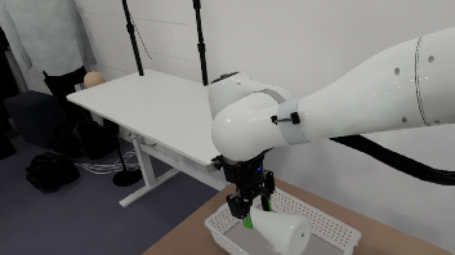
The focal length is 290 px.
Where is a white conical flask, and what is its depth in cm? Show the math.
Position in the image: (286, 237)
Edges: (257, 230), (309, 240)
Apparent size = √((309 − 257)² + (240 − 230)²) = 53 px
Real size ≈ 12.0 cm
Depth = focal length × real size ÷ apparent size = 290 × 12.0 ÷ 53 = 65.7 cm
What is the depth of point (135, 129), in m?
1.32
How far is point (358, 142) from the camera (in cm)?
41.6
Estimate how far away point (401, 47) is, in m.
0.35
